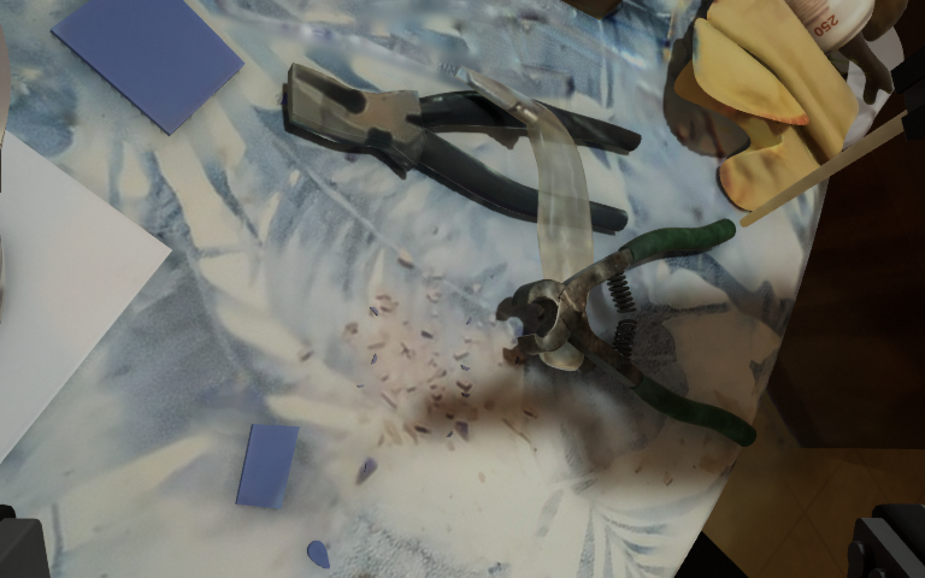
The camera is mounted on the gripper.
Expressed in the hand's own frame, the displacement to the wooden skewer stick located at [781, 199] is 9.5 cm right, 0.6 cm up and 16.5 cm forward.
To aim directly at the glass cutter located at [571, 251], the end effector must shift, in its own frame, down.
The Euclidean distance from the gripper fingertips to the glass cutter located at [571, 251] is 35.4 cm.
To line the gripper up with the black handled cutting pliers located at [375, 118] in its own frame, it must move 1.4 cm up.
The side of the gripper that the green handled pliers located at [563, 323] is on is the right.
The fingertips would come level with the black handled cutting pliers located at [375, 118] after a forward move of 33.1 cm.
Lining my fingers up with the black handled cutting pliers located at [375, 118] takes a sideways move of 4.0 cm left.
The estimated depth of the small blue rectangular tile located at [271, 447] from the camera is 36.7 cm.
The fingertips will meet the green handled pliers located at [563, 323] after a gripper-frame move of 5.1 cm right, 8.3 cm down and 31.0 cm forward.
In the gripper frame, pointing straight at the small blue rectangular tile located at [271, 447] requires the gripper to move down.
